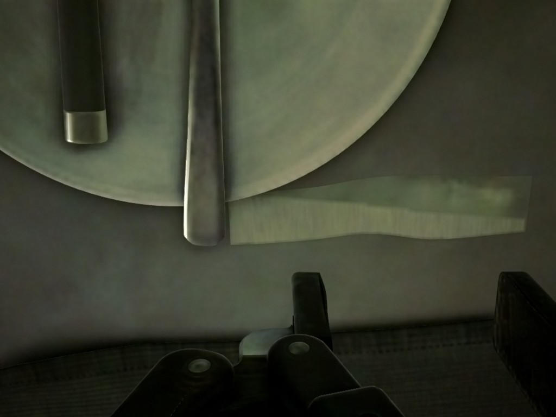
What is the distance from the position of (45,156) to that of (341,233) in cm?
12.3

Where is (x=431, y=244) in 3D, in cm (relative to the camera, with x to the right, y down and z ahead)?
(6.7, 1.5, 27.9)

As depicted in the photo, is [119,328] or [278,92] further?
[119,328]

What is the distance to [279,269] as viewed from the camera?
0.283 metres

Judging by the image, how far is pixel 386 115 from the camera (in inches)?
10.06

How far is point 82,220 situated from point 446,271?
0.524 ft

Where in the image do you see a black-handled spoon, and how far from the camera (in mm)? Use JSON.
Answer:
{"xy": [78, 51], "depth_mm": 218}

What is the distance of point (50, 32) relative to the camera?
0.758 feet

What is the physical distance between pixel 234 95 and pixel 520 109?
114mm

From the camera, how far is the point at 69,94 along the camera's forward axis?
0.734 ft

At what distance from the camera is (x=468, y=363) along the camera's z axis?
11.81 inches

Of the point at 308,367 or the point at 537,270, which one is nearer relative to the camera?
the point at 308,367

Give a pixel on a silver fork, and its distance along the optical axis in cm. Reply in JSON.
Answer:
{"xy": [203, 73], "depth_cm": 21.9}

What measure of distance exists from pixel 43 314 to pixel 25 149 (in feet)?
0.295

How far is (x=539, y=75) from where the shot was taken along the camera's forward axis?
250 mm

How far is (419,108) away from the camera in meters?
0.255

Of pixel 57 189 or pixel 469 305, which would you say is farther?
pixel 469 305

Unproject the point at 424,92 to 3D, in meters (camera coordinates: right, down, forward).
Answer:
(0.058, -0.045, 0.252)

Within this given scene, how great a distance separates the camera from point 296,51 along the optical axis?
0.765 ft
